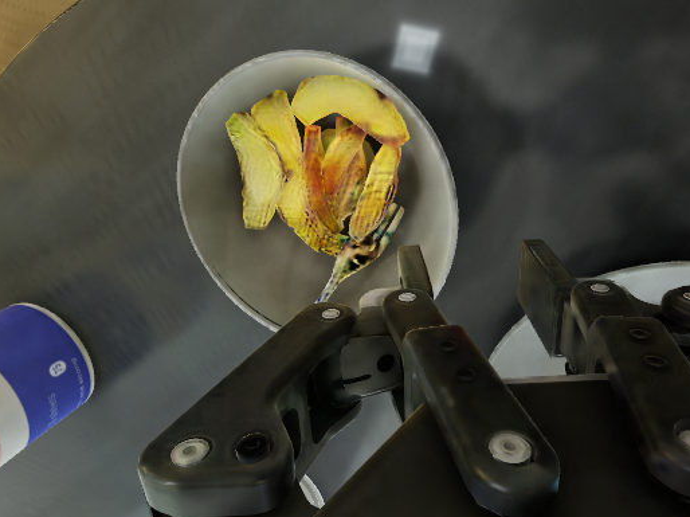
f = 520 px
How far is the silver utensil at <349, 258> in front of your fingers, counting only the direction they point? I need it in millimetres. roughly 96 mm
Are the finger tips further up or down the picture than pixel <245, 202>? down
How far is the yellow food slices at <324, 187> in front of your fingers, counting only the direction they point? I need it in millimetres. roughly 109 mm
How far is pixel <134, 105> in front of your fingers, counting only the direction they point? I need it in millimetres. roughly 185 mm
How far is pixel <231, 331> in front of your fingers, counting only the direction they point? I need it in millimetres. roughly 170 mm
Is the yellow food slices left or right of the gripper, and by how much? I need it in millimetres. 56 mm left
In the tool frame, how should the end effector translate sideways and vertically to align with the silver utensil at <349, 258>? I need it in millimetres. 42 mm left, 35 mm down
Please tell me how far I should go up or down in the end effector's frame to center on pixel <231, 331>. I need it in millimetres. 122 mm down
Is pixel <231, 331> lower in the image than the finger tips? yes
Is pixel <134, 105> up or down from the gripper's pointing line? up
